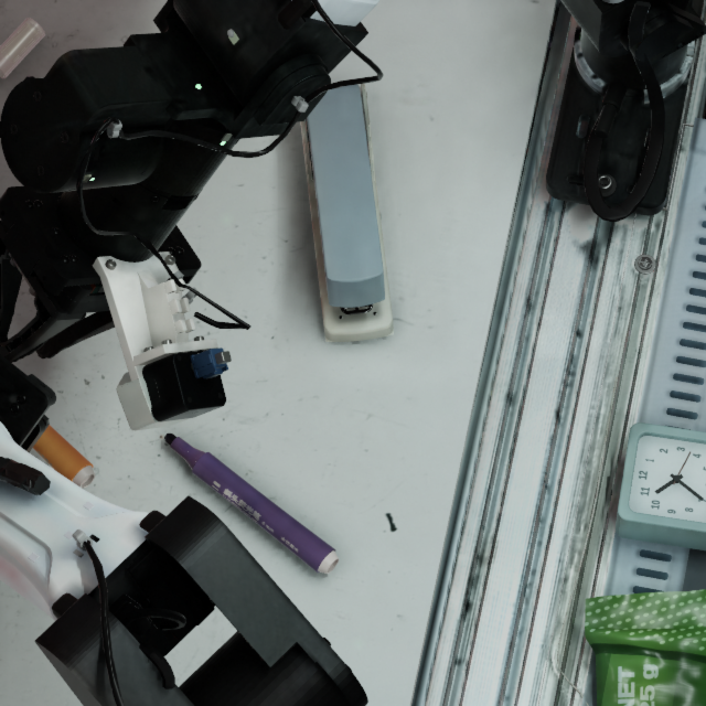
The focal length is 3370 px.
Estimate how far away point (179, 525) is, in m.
1.423
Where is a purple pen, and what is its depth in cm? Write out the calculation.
Pixel: (306, 548)
Edges: (166, 433), (334, 567)
Span in the image = √((334 - 166)² + (567 - 433)²) = 215 px
Actual span ≈ 12.5 cm
Depth = focal length · actual span / span in the image = 3370 · 12.5 / 215 = 195.9 cm
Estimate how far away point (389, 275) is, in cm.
195.5
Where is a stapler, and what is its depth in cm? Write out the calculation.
Pixel: (352, 263)
Edges: (311, 217), (379, 210)
Span in the image = √((379 - 311)² + (217 - 210)²) = 68 px
Actual span ≈ 4.0 cm
Depth = focal length · actual span / span in the image = 3370 · 4.0 / 68 = 198.2 cm
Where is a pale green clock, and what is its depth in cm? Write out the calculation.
Pixel: (673, 496)
Edges: (666, 544), (684, 429)
Span in the image = √((684 - 666)² + (544 - 429)²) = 116 px
Actual span ≈ 6.5 cm
Depth = focal length · actual span / span in the image = 3370 · 6.5 / 116 = 188.8 cm
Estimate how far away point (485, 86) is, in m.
2.005
